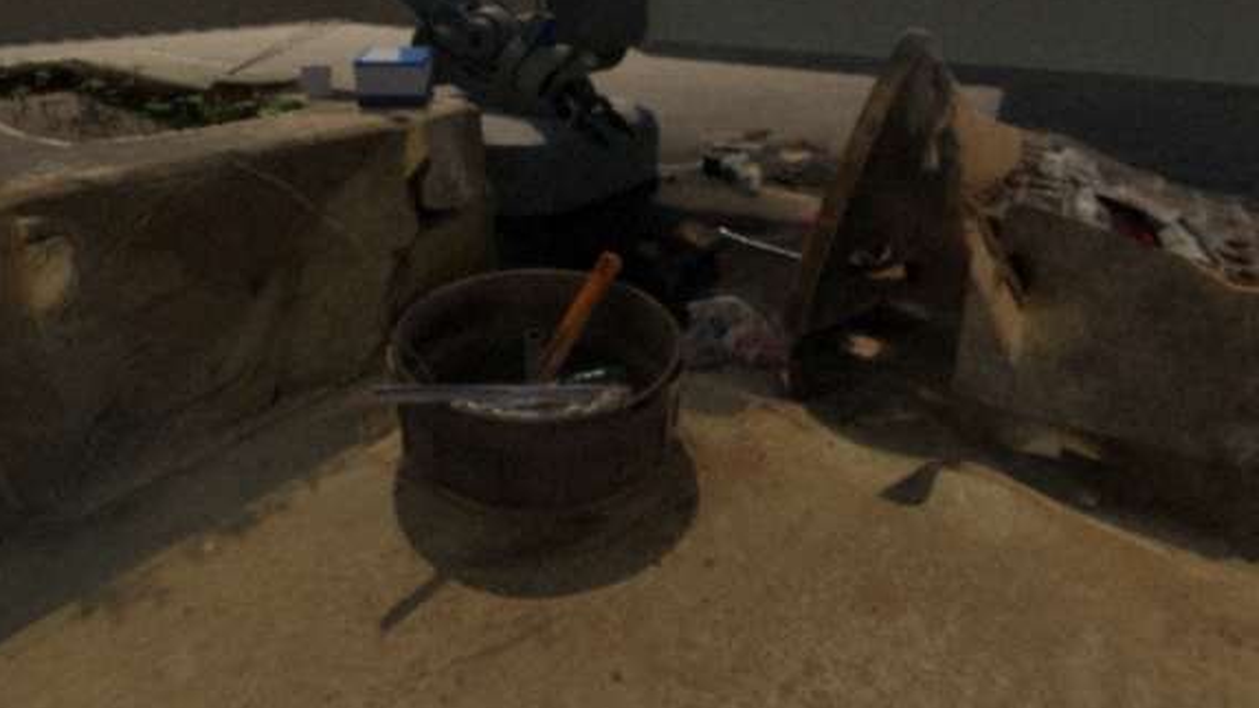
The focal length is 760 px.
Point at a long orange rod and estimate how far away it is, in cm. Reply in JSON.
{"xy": [546, 368], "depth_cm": 100.8}
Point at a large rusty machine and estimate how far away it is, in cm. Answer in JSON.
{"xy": [1148, 262], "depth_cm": 90.7}
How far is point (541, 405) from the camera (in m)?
0.956
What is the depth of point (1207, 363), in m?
0.927
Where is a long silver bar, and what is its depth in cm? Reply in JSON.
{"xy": [433, 392], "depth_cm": 80.2}
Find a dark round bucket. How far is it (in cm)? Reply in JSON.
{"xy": [497, 478], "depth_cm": 82.8}
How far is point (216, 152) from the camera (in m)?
0.896
